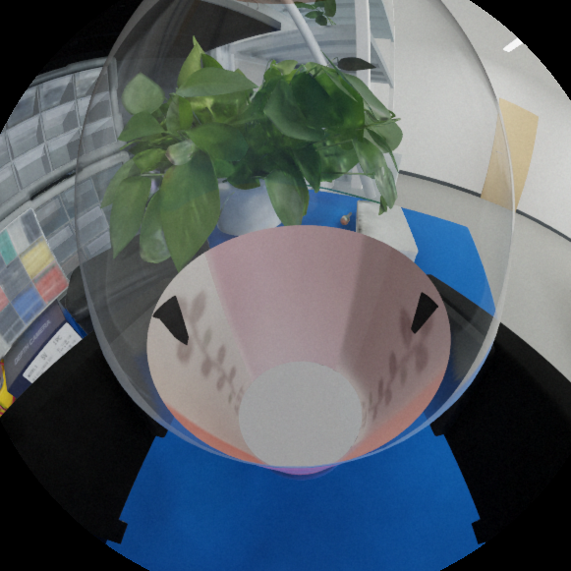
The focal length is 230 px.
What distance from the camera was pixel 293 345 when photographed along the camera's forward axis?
111mm

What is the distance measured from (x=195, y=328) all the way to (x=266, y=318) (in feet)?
0.118

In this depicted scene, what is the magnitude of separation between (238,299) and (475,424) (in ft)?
0.260

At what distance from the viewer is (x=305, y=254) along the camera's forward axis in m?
0.078

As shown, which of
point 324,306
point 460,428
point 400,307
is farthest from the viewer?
point 324,306

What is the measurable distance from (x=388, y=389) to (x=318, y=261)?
5.2cm

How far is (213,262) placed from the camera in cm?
6.6

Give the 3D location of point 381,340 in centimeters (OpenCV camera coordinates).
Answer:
(3.4, 2.0, 7.4)

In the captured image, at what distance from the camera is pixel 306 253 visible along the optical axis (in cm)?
7.8

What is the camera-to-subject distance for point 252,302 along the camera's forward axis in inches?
3.37

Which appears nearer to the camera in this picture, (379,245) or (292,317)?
(379,245)

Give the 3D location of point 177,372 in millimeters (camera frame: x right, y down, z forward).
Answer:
(-27, 22, 49)

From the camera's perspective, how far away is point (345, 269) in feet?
0.250

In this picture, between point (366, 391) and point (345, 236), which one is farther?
point (366, 391)

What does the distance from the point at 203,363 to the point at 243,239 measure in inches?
1.68

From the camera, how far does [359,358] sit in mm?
93

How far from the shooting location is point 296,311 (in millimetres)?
96
